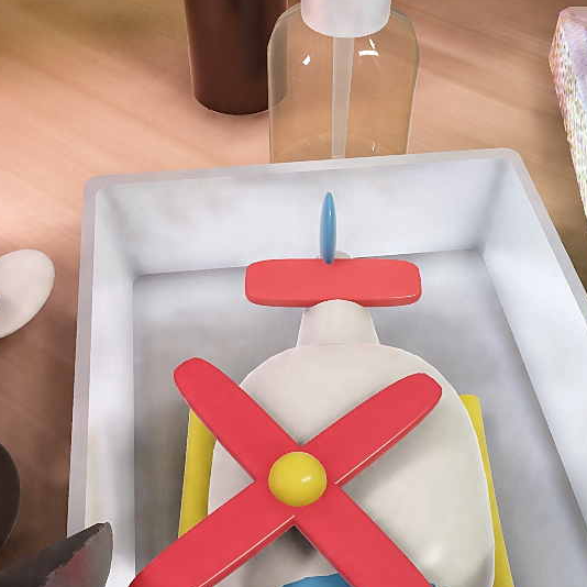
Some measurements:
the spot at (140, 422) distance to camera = 20.4 centimetres
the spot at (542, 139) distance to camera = 28.4 centimetres
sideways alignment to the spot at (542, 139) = Right 7.1 centimetres
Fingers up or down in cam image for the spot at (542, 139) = Up
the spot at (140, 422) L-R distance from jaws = Left 4.8 centimetres
